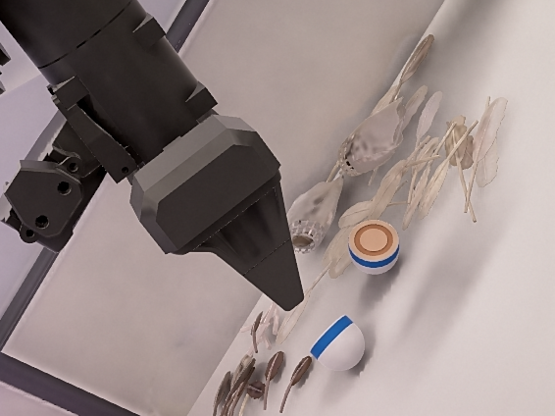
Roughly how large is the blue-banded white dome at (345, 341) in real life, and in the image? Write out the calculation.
True size ≈ 2.6 cm
Opposite edges: (323, 364), (359, 328)
Size in pixels = √((359 - 323)² + (364 - 328)²) = 51 px
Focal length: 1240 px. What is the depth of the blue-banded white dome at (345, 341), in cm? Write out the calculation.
Depth = focal length × true size / size in pixels = 1240 × 2.6 / 51 = 63.2 cm
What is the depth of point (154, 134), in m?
0.574
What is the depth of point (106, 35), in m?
0.562
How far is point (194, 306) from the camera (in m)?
0.789
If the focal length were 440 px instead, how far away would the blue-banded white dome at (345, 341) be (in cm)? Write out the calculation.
Depth = focal length × true size / size in pixels = 440 × 2.6 / 51 = 22.4 cm
